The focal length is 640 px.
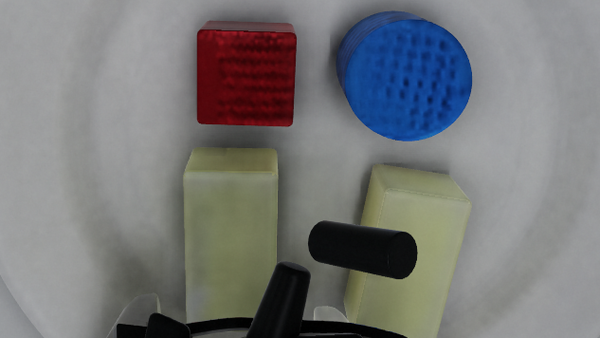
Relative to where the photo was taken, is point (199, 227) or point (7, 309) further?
point (7, 309)

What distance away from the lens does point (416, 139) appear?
0.136 meters

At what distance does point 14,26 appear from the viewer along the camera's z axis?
13.6 cm

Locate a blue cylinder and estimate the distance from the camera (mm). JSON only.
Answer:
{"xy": [412, 60], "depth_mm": 130}

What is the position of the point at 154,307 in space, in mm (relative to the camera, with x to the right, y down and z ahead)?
(-29, 28, 128)

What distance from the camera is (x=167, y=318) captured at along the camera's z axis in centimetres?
7.0

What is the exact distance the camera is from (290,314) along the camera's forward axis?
6.5 centimetres

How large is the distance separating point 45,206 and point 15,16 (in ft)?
0.149

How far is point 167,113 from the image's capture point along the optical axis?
6.09 inches

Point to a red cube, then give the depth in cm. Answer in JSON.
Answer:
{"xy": [246, 81], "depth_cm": 13.2}

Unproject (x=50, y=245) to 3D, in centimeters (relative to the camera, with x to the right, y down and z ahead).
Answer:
(-6.1, 1.9, 15.5)

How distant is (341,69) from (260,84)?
1.9 cm

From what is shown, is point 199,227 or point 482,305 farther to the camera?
point 482,305

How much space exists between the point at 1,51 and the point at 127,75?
0.028m

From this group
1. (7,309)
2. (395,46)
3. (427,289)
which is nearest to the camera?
(395,46)

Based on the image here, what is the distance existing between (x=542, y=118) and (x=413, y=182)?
0.039m

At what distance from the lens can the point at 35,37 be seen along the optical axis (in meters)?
0.138

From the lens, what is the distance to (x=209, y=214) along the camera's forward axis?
14.2cm

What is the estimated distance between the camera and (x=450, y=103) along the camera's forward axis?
13.4 cm
